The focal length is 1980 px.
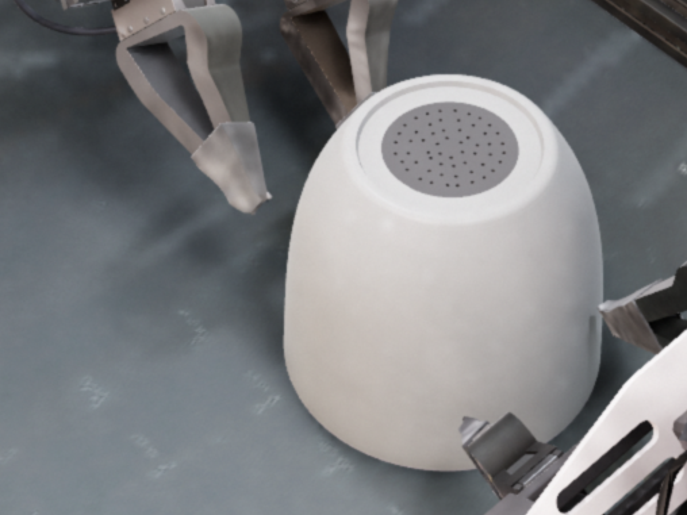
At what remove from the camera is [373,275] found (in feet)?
2.242

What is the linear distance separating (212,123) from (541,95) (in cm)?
19.1

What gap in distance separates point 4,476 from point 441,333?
0.577ft

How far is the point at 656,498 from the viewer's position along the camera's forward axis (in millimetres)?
593

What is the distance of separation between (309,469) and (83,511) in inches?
3.32

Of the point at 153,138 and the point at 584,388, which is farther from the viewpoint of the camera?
the point at 153,138

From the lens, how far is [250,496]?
2.388 ft

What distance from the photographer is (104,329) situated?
2.570 ft

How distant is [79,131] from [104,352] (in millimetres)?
126

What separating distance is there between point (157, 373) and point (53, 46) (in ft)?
0.657

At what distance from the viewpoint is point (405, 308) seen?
68.4cm

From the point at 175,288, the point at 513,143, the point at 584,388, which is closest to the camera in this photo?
the point at 513,143

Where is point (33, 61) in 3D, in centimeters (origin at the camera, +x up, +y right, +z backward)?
(8.8, -14.0, -89.1)

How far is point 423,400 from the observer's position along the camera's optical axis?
707 mm

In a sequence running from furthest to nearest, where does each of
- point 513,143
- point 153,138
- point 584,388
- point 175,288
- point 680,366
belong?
point 153,138 > point 175,288 > point 584,388 > point 513,143 > point 680,366

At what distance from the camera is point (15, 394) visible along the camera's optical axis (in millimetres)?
762

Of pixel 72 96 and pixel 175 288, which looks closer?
pixel 175 288

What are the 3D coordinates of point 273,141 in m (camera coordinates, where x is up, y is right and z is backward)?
(0.050, -0.030, -0.854)

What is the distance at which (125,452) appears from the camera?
2.435ft

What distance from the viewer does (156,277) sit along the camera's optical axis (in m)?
0.801

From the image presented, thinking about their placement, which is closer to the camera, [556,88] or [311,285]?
[311,285]

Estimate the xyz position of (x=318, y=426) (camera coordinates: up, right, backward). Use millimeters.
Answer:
(-64, -9, -750)
